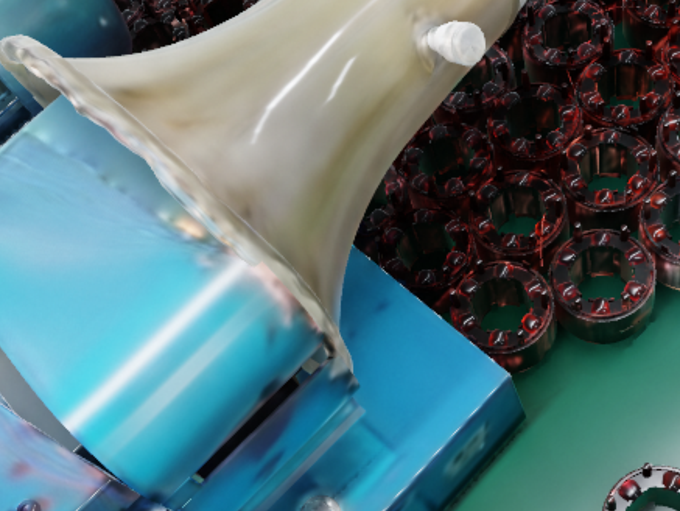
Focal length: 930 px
* **measured depth of point x=601, y=55:** 49.3 centimeters
* **camera range to point x=234, y=201:** 29.8 centimeters
* **point-to-point distance point x=280, y=500–point x=669, y=148:** 25.3 centimeters
* **sensor-to-point x=280, y=500 distance:** 40.0 centimeters
* **depth at point x=669, y=148:** 45.9 centimeters
